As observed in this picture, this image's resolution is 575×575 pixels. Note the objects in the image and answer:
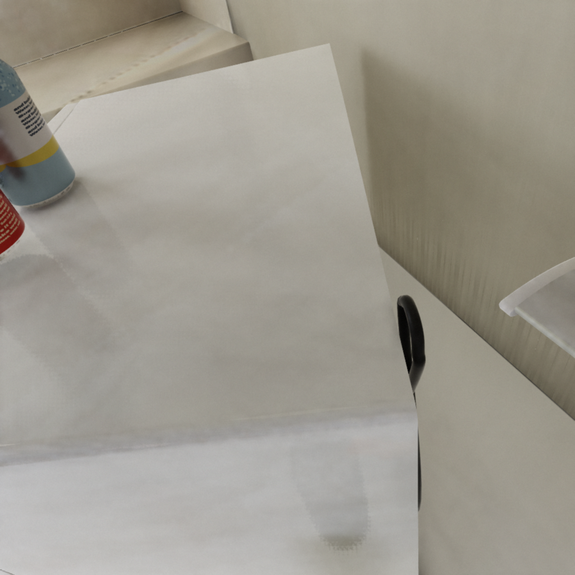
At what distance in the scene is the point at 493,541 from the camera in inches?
16.44

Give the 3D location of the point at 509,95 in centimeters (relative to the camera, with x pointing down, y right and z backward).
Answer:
(-16.6, 19.1, -38.0)

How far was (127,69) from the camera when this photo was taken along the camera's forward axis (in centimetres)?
104.0

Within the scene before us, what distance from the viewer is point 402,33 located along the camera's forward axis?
0.472 meters

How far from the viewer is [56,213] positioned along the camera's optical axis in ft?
1.295

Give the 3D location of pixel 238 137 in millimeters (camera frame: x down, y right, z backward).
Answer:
(-144, -47, -423)

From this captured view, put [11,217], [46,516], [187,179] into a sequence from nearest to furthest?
1. [46,516]
2. [11,217]
3. [187,179]

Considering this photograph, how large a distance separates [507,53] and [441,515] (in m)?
0.429

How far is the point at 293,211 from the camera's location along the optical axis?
0.319 m

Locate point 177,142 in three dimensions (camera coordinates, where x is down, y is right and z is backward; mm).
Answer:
(-146, -111, -445)

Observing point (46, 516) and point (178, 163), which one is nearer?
point (46, 516)

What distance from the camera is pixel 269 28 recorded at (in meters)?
0.849

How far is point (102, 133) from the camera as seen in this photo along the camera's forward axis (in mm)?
506

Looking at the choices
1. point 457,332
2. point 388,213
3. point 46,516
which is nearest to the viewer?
point 46,516

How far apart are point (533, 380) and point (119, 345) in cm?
47.3

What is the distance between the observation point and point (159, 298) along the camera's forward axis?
0.282 m

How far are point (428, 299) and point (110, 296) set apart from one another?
0.474 meters

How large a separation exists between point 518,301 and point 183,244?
0.234 meters

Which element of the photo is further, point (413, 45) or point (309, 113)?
point (413, 45)

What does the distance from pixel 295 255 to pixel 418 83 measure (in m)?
0.314

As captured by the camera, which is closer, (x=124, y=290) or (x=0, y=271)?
(x=124, y=290)

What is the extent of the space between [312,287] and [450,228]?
34.4 centimetres

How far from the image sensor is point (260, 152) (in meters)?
0.392
